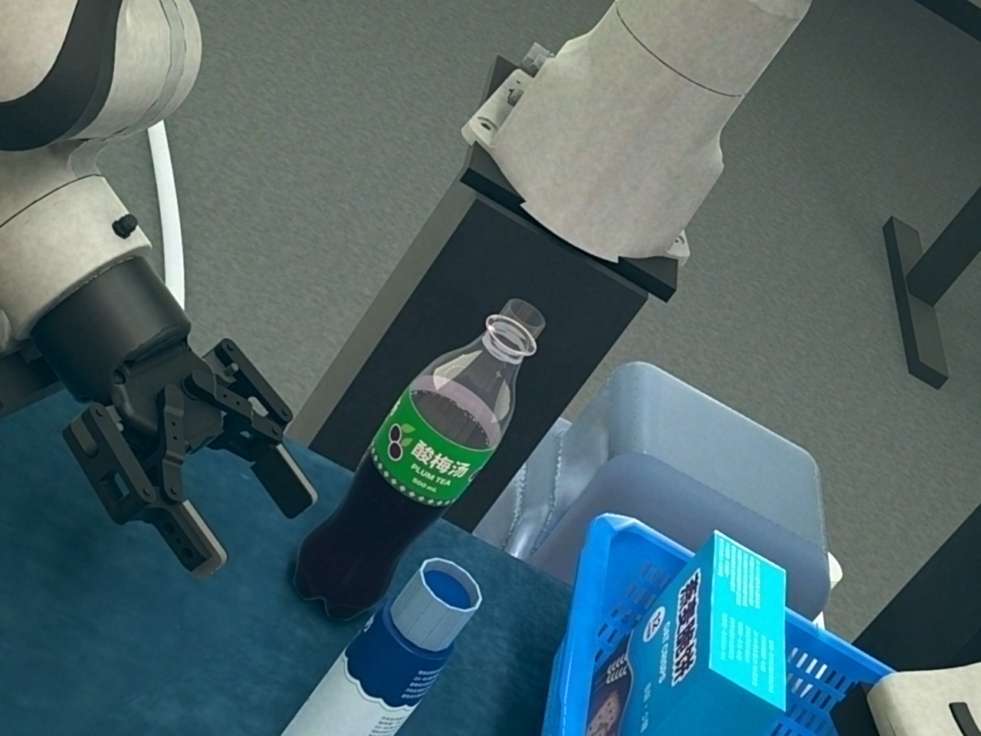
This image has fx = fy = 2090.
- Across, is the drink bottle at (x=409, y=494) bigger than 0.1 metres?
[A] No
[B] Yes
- A
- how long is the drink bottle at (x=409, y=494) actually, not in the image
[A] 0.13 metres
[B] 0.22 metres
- B
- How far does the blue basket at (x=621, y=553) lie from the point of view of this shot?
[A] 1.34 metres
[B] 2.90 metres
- A
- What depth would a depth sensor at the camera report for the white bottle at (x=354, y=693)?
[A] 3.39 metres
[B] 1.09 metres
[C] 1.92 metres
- B
